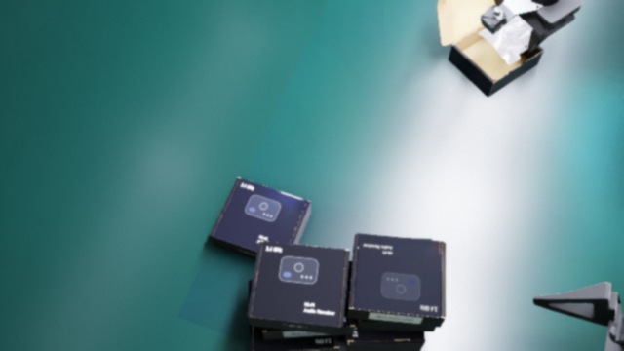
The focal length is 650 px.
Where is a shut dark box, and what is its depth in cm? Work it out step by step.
Location: (290, 274)
Opposite edges: (252, 282), (346, 292)
Size in the image = sqrt((346 - 252)**2 + (292 - 282)**2) = 95 px
Actual size ~ 10.6 cm
Distance from the camera = focal length * actual size / size in the image = 650 * 10.6 / 95 = 72.5 cm
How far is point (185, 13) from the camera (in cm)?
108.2
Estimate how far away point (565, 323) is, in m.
0.824
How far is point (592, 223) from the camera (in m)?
0.891
